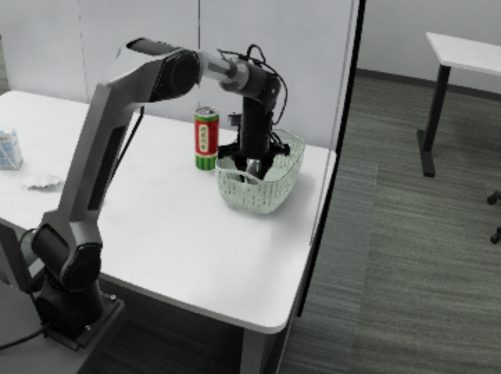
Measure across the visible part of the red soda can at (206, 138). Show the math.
Actual span ≈ 15.1 cm
Opposite edges: (206, 107), (206, 171)
Span in pixels = 171 - 107 = 64 px
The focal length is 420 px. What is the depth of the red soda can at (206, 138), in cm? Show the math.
Depth = focal length * actual span / span in pixels = 420 * 15.1 / 64 = 99.1 cm
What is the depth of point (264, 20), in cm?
99.4
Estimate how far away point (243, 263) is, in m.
0.71
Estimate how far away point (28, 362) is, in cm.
48.3
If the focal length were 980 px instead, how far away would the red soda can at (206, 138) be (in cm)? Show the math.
Depth = focal length * actual span / span in pixels = 980 * 15.1 / 64 = 231.2 cm
